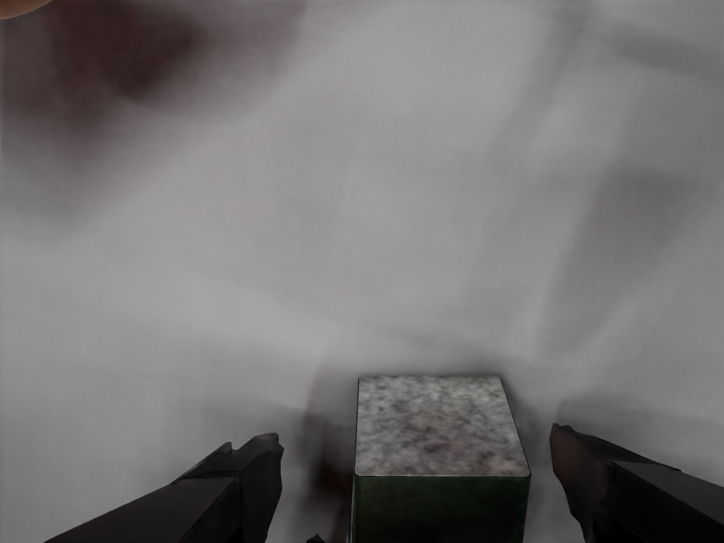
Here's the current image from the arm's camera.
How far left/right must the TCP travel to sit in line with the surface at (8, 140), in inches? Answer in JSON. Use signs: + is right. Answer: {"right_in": -3.6}
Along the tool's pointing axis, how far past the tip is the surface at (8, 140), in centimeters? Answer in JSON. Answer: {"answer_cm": 2.0}
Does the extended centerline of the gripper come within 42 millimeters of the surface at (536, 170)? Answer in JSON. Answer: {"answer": false}
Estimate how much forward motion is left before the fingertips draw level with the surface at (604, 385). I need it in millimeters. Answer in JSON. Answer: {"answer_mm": 21}
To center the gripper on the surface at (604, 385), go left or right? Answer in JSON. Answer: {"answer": "right"}
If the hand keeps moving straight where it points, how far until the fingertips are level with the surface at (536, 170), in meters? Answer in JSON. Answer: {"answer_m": 0.018}
